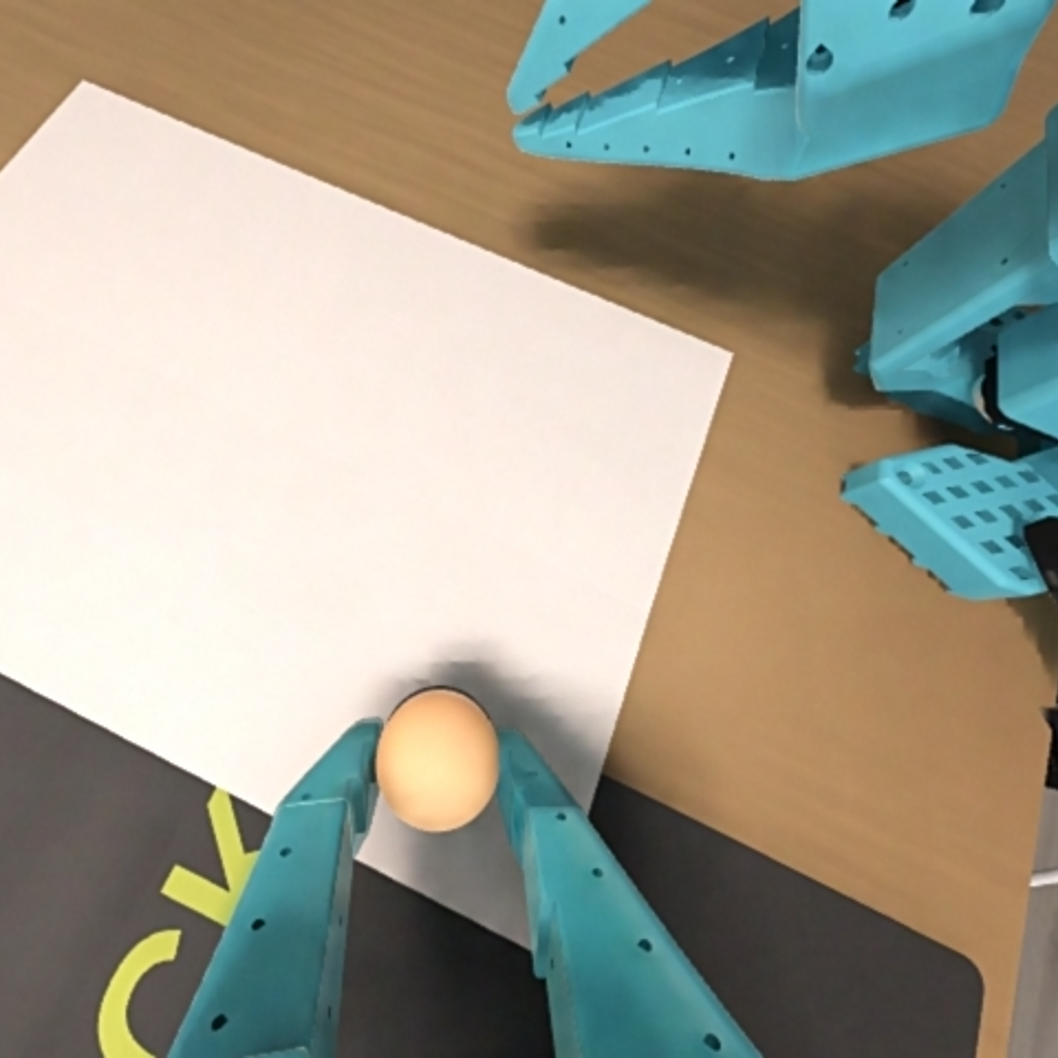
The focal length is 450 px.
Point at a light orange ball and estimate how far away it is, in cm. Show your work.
Position in the image: (433, 761)
Edge pixels: (376, 758), (498, 758)
Size in pixels = 498 - 376 = 122 px
True size ≈ 2.3 cm
Depth = focal length * true size / size in pixels = 450 * 2.3 / 122 = 8.5 cm
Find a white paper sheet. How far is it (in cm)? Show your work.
Position in the image: (488, 450)
Edge pixels: (123, 737), (352, 194)
Size in pixels = sqrt((352 - 123)^2 + (737 - 194)^2) = 589 px
True size ≈ 21.2 cm
Depth = focal length * true size / size in pixels = 450 * 21.2 / 589 = 16.2 cm
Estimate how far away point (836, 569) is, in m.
0.159
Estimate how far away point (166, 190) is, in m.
0.184
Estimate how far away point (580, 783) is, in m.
0.136
